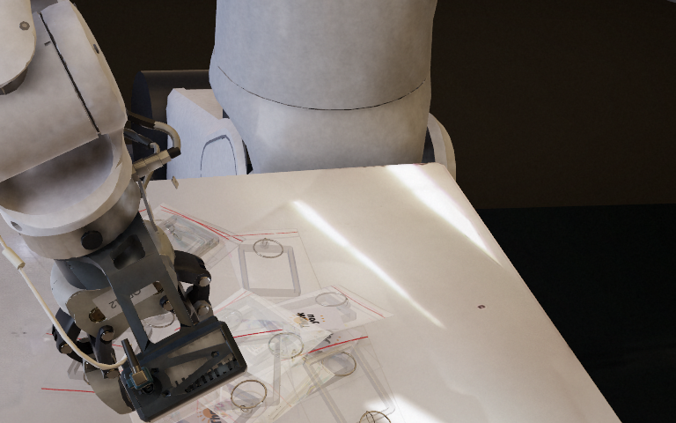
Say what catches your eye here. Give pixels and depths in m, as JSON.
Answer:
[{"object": "bagged keychain", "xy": [258, 267], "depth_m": 1.091}]

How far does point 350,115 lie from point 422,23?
0.11 metres

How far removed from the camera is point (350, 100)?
1.31 metres

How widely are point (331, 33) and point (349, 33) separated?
18 millimetres

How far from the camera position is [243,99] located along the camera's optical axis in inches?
52.84

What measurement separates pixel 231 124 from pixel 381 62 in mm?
202

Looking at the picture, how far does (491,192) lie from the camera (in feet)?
8.61

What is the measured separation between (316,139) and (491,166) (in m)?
1.42

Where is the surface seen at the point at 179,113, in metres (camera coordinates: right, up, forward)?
(-0.193, 0.119, 1.661)

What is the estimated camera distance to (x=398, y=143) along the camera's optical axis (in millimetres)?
1349

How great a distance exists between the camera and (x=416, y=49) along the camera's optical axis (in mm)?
1335

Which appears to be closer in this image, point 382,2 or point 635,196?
point 382,2

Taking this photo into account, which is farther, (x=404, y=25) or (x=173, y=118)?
(x=173, y=118)

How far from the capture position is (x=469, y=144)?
9.050 ft

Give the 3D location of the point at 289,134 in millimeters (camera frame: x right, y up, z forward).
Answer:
(-47, 75, 1322)

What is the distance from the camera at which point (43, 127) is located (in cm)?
72.8

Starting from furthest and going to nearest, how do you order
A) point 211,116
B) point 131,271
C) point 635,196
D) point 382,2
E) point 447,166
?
1. point 635,196
2. point 211,116
3. point 447,166
4. point 382,2
5. point 131,271

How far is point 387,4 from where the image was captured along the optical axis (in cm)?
127.7
